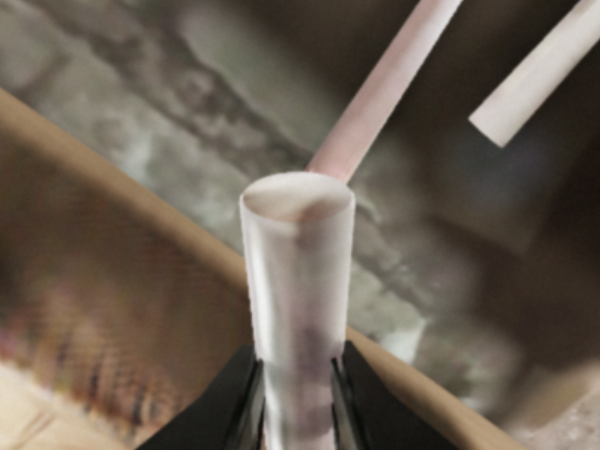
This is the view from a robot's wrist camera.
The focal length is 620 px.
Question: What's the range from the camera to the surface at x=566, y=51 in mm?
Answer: 296 millimeters

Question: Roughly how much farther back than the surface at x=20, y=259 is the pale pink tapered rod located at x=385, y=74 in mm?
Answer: 50 millimeters

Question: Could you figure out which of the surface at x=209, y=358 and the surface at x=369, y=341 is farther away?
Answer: the surface at x=369, y=341

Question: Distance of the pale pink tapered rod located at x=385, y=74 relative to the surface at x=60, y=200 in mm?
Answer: 167 millimeters

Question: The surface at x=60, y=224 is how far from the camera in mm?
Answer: 282 millimeters

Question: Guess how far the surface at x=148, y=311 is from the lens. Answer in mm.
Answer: 284 millimeters

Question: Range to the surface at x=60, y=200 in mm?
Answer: 293 millimeters

